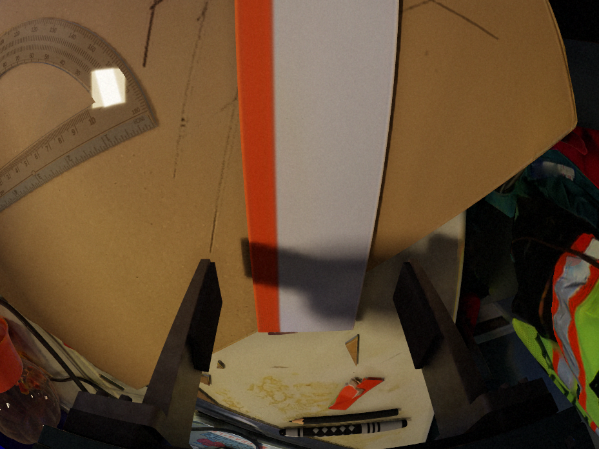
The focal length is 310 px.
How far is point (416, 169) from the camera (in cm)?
12.6
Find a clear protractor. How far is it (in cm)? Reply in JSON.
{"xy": [50, 153], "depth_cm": 11.3}
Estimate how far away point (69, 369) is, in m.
0.222
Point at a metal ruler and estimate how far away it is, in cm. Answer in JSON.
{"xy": [269, 431], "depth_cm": 29.8}
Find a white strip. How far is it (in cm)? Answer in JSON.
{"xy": [315, 73], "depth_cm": 9.9}
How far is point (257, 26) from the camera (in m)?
0.088
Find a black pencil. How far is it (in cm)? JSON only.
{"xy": [395, 413], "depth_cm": 26.4}
